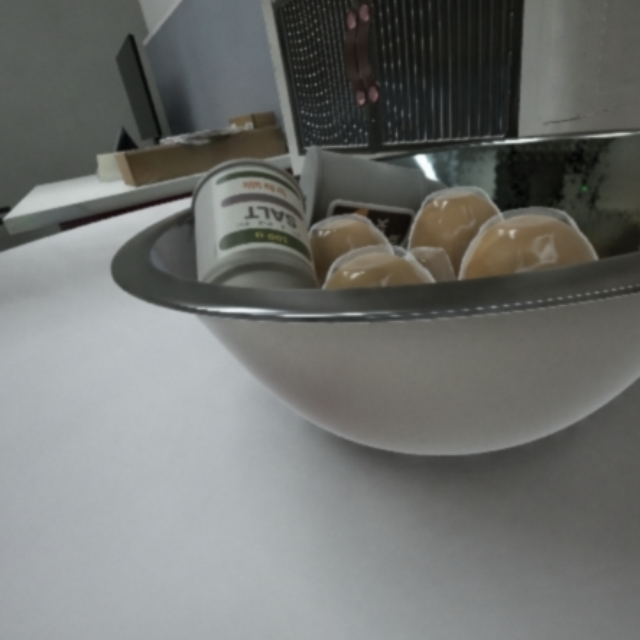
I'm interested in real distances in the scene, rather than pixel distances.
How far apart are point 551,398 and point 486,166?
15.2cm

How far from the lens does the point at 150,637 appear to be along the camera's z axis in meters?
0.094

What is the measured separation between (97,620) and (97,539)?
2.5 centimetres

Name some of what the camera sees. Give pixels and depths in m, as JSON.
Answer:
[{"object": "long cardboard box", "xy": [204, 149], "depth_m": 1.104}, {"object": "monitor", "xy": [143, 101], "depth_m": 1.870}]

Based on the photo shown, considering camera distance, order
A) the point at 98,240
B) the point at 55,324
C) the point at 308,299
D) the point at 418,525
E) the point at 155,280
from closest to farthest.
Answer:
the point at 308,299 → the point at 155,280 → the point at 418,525 → the point at 55,324 → the point at 98,240

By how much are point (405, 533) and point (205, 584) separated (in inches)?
2.03

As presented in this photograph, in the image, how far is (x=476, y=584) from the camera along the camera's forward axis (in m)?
0.091

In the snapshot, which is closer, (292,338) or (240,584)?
(292,338)

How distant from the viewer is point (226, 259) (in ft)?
0.392

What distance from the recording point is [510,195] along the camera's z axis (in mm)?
193

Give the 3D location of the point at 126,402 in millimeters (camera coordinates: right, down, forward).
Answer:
(-86, 36, 183)

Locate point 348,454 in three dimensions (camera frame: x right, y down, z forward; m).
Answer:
(0.009, 0.043, 0.132)

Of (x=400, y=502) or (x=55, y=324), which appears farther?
(x=55, y=324)

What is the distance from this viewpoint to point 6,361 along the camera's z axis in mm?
244

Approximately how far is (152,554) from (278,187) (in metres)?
0.119

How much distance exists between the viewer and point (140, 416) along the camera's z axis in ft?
0.562

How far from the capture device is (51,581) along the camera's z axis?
111 millimetres

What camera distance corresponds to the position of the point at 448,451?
0.105 metres
